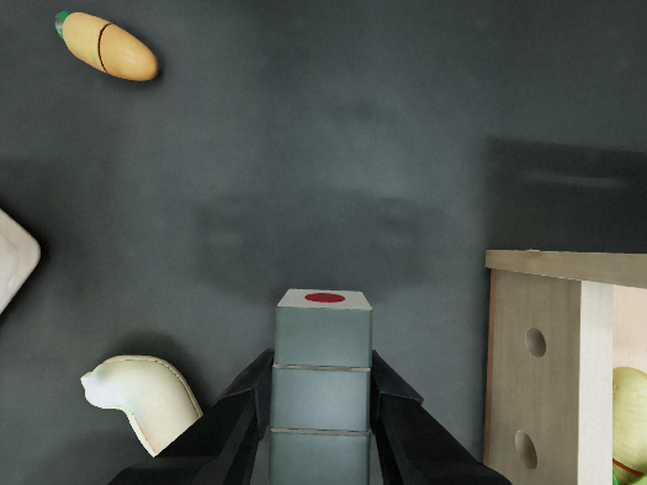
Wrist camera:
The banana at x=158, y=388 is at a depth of 0.17 m.
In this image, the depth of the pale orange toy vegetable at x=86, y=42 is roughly 0.17 m.
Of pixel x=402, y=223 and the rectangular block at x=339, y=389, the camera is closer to the rectangular block at x=339, y=389.
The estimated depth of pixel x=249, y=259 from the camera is 0.20 m.
